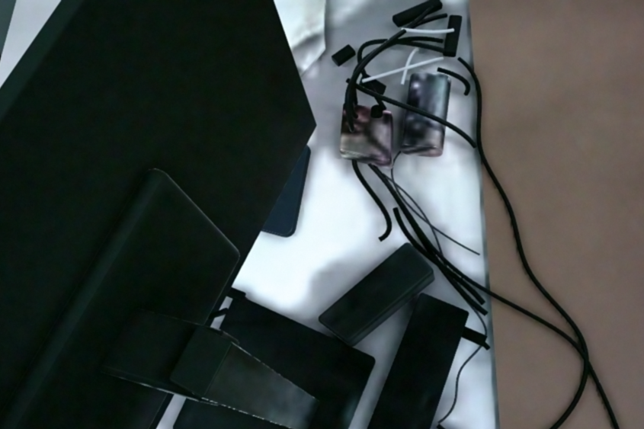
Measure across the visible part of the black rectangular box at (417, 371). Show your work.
Actual size ≈ 5.6 cm
Edges: (393, 362), (445, 382)
Size in pixels = √((445 − 393)² + (382 − 362)²) = 56 px
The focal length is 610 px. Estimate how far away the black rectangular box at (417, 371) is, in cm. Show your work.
Distance = focal length × actual size / size in pixels = 610 × 5.6 / 56 = 61.0 cm
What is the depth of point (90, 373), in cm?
38.0
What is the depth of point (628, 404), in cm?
59.3
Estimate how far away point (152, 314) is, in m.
0.395
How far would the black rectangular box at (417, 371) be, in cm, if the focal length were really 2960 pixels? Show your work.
Distance = focal length × actual size / size in pixels = 2960 × 5.6 / 56 = 296.0 cm
